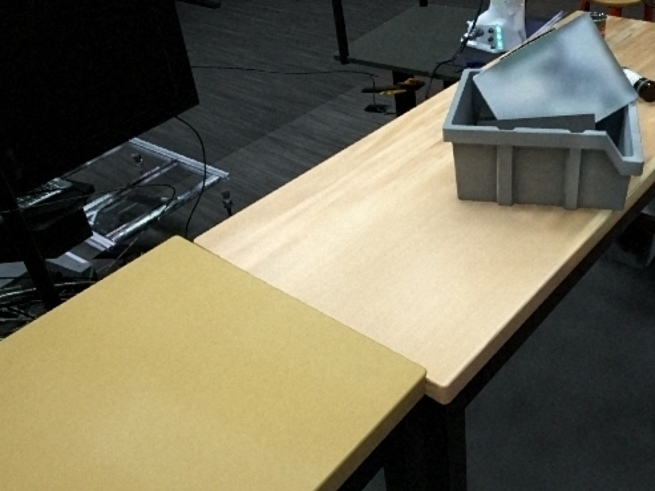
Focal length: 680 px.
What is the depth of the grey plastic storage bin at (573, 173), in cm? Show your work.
Actual size ≈ 35.2 cm
Edge pixels: (442, 130), (644, 158)
Size in pixels = √((644 − 442)² + (158 − 130)²) = 204 px
Distance from the camera = focal length × actual size ÷ size in pixels = 680 × 35.2 ÷ 204 = 117.3 cm
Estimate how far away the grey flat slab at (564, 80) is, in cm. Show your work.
Actual size ≈ 25.6 cm
Edge pixels: (500, 119), (612, 52)
Size in pixels = √((612 − 500)² + (119 − 52)²) = 131 px
Distance from the camera = focal length × actual size ÷ size in pixels = 680 × 25.6 ÷ 131 = 132.9 cm
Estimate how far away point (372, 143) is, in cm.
153.7
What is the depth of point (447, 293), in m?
1.088
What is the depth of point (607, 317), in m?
2.411
